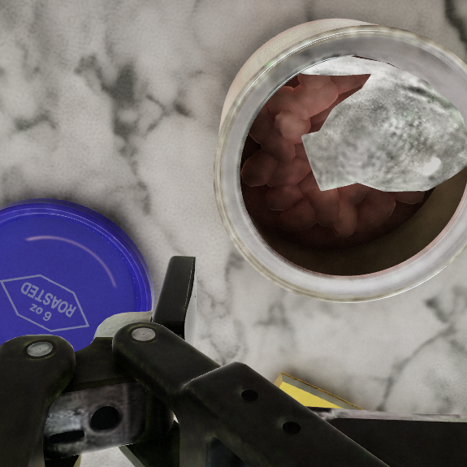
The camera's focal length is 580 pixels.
Operator: How distant is the surface at (417, 324) from the gripper fingertips? In mm, please. Digits only.
Robot: 108
Operator: Should you shift left or right to be lined up with the surface at (209, 92)?
Robot: left
Operator: How far ahead, along the approach direction, is the surface at (209, 92) from the gripper fingers? In mm, please. Digits only.
Robot: 74
